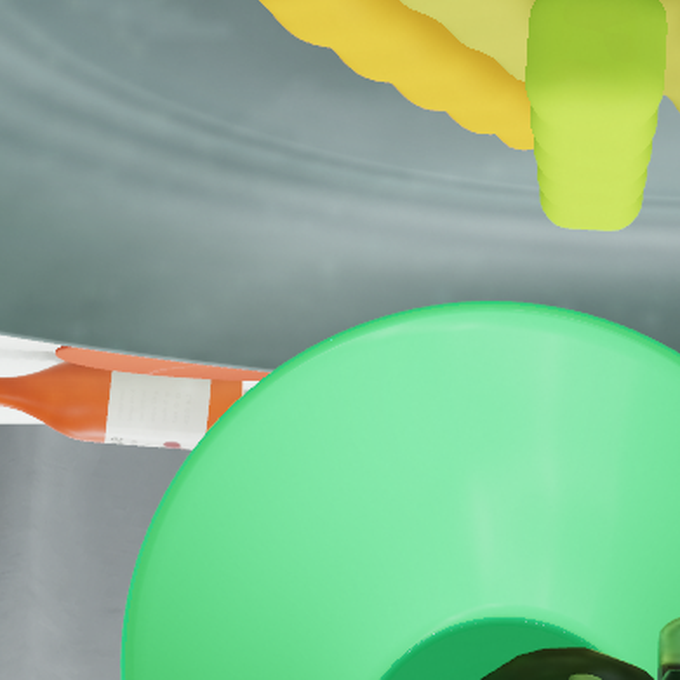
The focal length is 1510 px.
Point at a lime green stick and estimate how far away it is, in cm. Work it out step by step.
Pixel: (607, 32)
Edge pixels: (530, 102), (657, 109)
Size in pixels = sqrt((657 - 530)**2 + (109 - 102)**2) = 127 px
Real size ~ 1.1 cm
Distance from the camera = focal length * real size / size in pixels = 1510 * 1.1 / 127 = 13.1 cm
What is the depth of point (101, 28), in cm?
17.7
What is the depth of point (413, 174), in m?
0.24
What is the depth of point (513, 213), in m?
0.26
